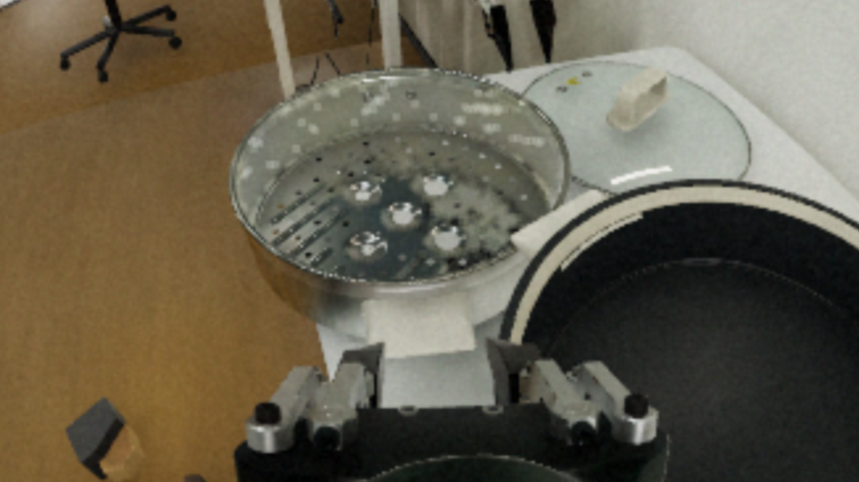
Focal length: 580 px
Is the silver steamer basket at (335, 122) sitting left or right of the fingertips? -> Left, that's it.
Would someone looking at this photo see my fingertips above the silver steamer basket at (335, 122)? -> No.
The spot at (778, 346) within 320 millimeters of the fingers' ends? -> yes
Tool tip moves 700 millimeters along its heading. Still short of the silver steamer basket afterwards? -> no
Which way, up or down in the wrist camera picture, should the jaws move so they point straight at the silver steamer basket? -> Up in the wrist-cam view.
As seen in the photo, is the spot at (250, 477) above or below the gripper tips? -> The spot at (250, 477) appears below the gripper tips in the photo.
